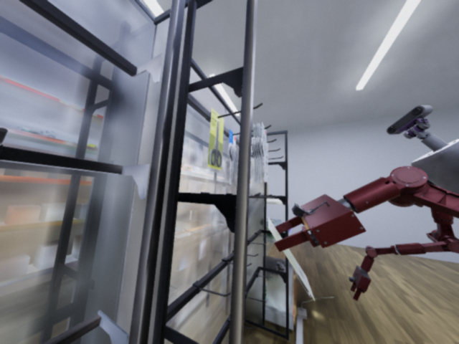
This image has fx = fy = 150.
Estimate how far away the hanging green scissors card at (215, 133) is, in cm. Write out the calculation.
True size: about 19.3 cm
Endpoints: (214, 168), (217, 112)
Apparent size = sqrt((217 - 214)^2 + (168 - 112)^2) = 56 px
Distance = focal length * true size / apparent size = 150 * 19.3 / 56 = 51.7 cm
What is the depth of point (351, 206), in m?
0.338
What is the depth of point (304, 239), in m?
0.335
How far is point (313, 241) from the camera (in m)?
0.312
